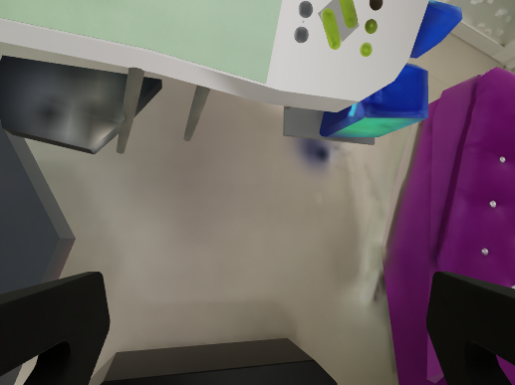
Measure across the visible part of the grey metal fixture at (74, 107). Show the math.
True size: about 7.3 cm
Endpoints: (70, 149), (78, 66)
Apparent size = sqrt((78 - 70)^2 + (149 - 66)^2) = 83 px
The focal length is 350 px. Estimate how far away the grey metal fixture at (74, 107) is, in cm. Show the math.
Depth = focal length * true size / apparent size = 350 * 7.3 / 83 = 30.8 cm
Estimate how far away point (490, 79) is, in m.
1.075
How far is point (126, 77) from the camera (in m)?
0.321
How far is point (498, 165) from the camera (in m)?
1.018
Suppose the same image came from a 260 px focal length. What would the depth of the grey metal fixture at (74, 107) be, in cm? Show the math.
Depth = focal length * true size / apparent size = 260 * 7.3 / 83 = 22.9 cm
